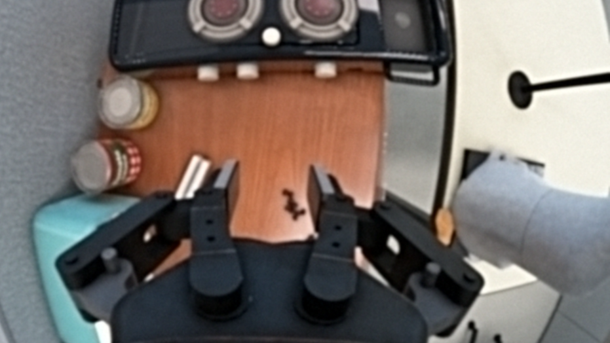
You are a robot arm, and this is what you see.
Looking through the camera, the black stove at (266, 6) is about 292 mm away.
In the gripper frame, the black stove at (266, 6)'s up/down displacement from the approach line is 131 mm up.
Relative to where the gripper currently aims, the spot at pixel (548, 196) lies 302 mm right and 42 mm down.
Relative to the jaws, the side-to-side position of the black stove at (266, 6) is 11 mm left.
